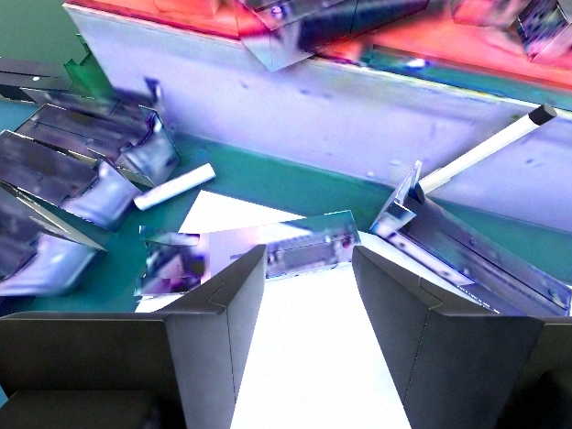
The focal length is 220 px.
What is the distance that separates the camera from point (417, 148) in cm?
19.4

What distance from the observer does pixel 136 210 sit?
230mm

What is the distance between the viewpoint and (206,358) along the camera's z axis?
48 mm

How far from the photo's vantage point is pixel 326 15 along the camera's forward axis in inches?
5.24

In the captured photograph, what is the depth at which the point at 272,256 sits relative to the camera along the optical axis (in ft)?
0.60

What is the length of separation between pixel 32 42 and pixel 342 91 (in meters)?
0.47

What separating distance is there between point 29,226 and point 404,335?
10.82 inches

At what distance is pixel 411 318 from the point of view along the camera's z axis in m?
0.06

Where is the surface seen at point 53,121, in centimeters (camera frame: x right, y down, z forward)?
(-24.3, -9.9, 23.9)

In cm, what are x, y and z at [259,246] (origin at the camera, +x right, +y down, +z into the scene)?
(-1.1, 1.4, 10.2)

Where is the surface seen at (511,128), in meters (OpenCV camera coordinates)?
(0.149, -0.057, 0.139)

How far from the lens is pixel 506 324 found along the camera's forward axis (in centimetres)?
3.8

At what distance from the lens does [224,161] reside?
0.829 ft

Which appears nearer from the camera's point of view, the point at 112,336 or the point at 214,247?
the point at 112,336

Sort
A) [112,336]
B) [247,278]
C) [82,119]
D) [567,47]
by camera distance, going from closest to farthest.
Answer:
[112,336] → [247,278] → [567,47] → [82,119]

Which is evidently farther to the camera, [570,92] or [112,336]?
[570,92]

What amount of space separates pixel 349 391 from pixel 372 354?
32 mm

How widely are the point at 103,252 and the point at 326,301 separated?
203 mm

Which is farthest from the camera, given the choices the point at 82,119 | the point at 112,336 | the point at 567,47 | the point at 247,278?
the point at 82,119

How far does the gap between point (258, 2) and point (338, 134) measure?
113 millimetres

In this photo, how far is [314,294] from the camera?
19.7 centimetres

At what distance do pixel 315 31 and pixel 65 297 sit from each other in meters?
0.28

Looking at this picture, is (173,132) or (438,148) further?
(173,132)
